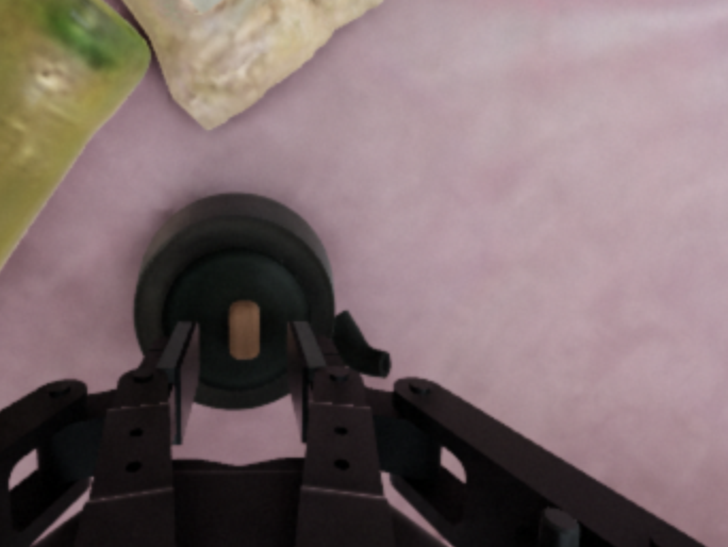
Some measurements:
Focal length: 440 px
Q: From the camera, how far is the black container located at (x=199, y=224)?
(A) 356 mm
(B) 164 mm
A: B
Q: Taking depth into account, what's the distance between pixel (x=271, y=330) and the black container located at (x=199, y=224)?
(A) 51 mm
(B) 29 mm
A: A
Q: If you stretched a string from pixel (x=156, y=445) straight to pixel (x=290, y=7), how long would it be?
(A) 282 mm
(B) 176 mm
(C) 453 mm
A: B
Q: Which is at less depth: pixel (x=271, y=330) or pixel (x=690, y=543)?
(A) pixel (x=690, y=543)
(B) pixel (x=271, y=330)
A: A
Q: For this image, determine the depth of pixel (x=103, y=105).
(A) 44 mm
(B) 24 mm
(C) 149 mm
(D) 81 mm
A: C
Q: Need the farther of pixel (x=156, y=445) and pixel (x=320, y=322) from the camera.
(A) pixel (x=156, y=445)
(B) pixel (x=320, y=322)
A: B
